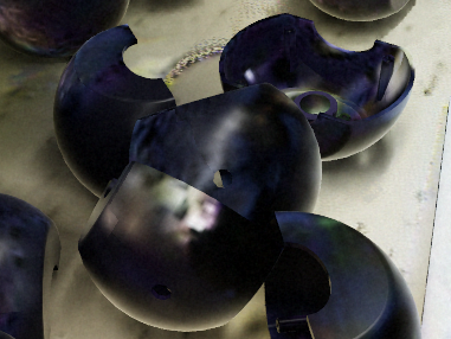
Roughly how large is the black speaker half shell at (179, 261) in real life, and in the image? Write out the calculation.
True span: about 6.0 cm
Edge pixels: (92, 213), (250, 300)
Span in the image = sqrt((250 - 92)^2 + (300 - 213)^2) = 180 px
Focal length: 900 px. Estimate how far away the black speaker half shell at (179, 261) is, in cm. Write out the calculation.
Depth = focal length * true span / span in the image = 900 * 6.0 / 180 = 30.0 cm
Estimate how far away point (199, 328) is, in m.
0.311
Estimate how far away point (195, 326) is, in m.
0.306
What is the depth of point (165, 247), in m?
0.282
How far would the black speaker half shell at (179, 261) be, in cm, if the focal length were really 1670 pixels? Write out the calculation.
Depth = focal length * true span / span in the image = 1670 * 6.0 / 180 = 55.7 cm
